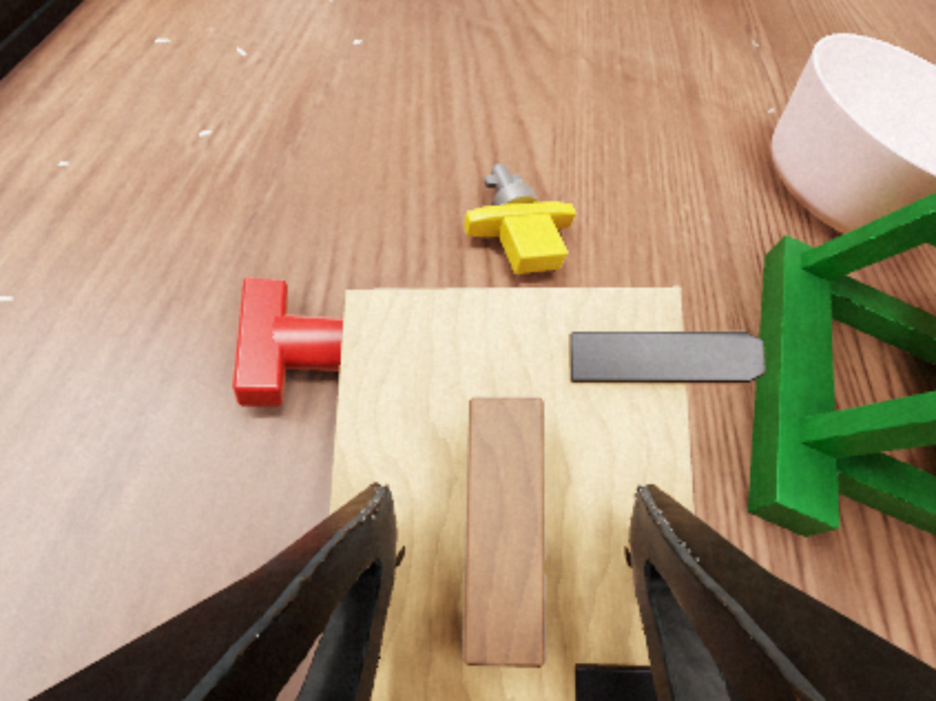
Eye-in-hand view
Find the gripper displacement, left-right and up-down in the camera view, that aligns it with the yellow knob located at 521,239.
A: right 1 mm; up 31 mm
B: right 1 mm; down 31 mm
A

Is the fingertip distance to the key located at 262,372 shorter than 40 mm?
A: Yes
B: No
B

Which way should I jog the tool to line it up with pixel 133,65, left or right?
A: right
B: left
B

wrist view, how much up or down to line the jaws with pixel 133,65?
A: down 89 mm
B: up 89 mm
B

fingertips to the yellow knob located at 521,239, forward component along the gripper's pointing direction only?
A: 59 mm
B: 107 mm
C: 32 mm
B

